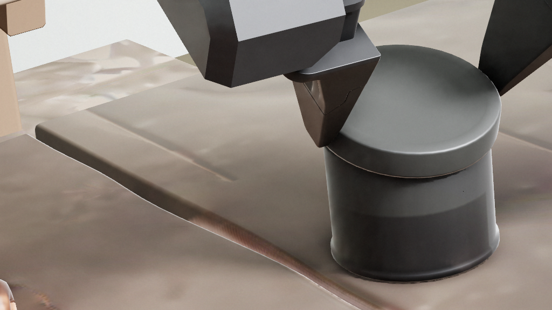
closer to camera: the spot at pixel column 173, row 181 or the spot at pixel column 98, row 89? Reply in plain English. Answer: The spot at pixel column 173, row 181.
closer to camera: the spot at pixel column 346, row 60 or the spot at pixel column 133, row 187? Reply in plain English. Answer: The spot at pixel column 346, row 60.
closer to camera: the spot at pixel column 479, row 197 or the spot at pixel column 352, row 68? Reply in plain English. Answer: The spot at pixel column 352, row 68.
